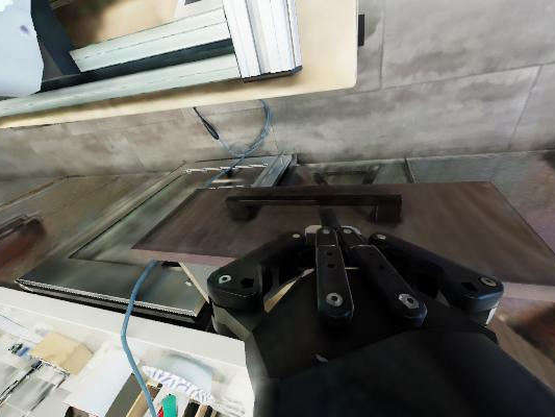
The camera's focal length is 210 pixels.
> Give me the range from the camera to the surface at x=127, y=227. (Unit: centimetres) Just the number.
74.7
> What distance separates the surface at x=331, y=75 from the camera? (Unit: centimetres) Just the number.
17.6
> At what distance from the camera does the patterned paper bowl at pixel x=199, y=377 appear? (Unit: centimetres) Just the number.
39.9
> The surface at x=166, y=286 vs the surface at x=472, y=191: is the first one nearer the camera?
No.
